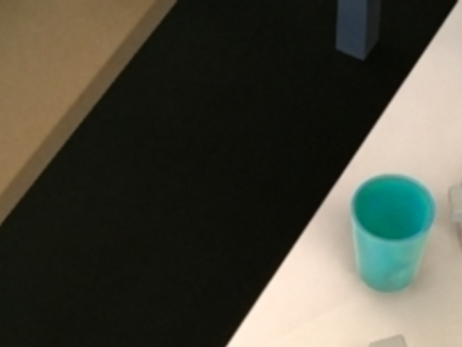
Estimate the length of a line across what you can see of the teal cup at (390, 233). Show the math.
Actual span ~ 3.6 cm
Endpoints: (353, 233), (428, 233)
Apparent span = 428 - 353 = 75 px
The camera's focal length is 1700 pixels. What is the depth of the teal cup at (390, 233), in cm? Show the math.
Depth = focal length * actual span / apparent span = 1700 * 3.6 / 75 = 81.6 cm
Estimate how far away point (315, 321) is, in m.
0.842
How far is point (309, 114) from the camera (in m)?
1.539
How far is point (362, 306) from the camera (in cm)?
84.6
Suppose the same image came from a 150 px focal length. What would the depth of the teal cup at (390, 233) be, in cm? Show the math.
Depth = focal length * actual span / apparent span = 150 * 3.6 / 75 = 7.2 cm
